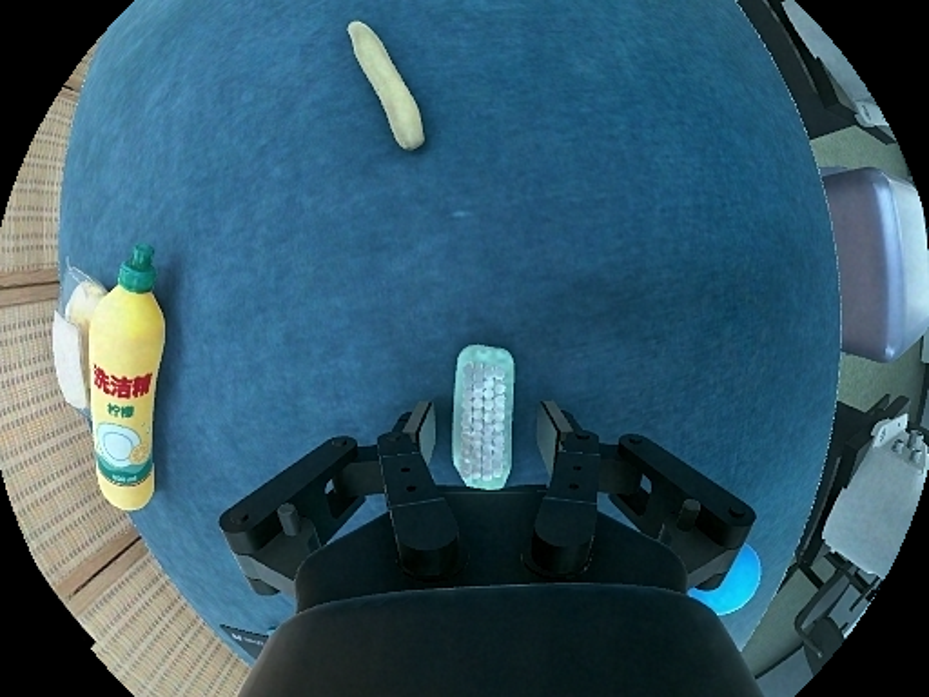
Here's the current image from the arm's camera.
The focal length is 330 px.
How far does the arm still need to advance before the fingertips are even with pixel (572, 382)? (in inches) Return JSON.

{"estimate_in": 0.6}

What is the depth gap between the gripper fingertips and pixel (822, 345), along the approach direction only? (in inches) Return JSON.

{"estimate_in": 0.6}

Lining up with pixel (256, 476) — what's the left/right and up/down move for the gripper? (in inches) Return JSON. Count left and down as positive.

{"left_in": 6.0, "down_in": 2.3}

what's the in-plane offset to pixel (572, 382) from the tool tip's line
(in inches) Return JSON. Count left and down as positive.

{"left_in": -1.7, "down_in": -0.6}

Pixel (822, 345) sits on which side of the fingers, left or right? Return JSON.

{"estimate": "right"}

How far above or below the gripper's pointing line is pixel (822, 345) in the wrist camera image? (in inches) Return JSON. Use signs: + is down.

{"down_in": -1.5}

